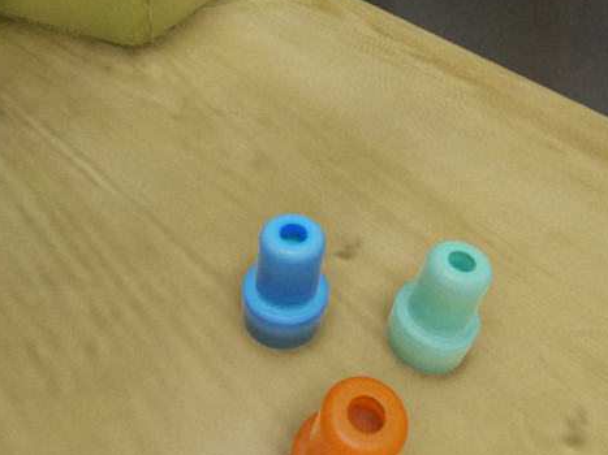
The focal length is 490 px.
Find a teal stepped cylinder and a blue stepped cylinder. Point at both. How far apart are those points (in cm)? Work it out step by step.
Teal stepped cylinder: at (457, 272), depth ≈ 13.1 cm
Blue stepped cylinder: at (283, 284), depth ≈ 13.4 cm
Gap in the image plane ≈ 4.7 cm
Depth gap = 13.4 - 13.1 = 0.3 cm
Total distance = √(gap in the image plane² + depth gap²) = √(4.7² + 0.3²) = 4.7 cm
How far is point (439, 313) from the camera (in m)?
0.137
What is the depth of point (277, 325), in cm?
14.1
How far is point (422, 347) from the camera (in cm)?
14.2
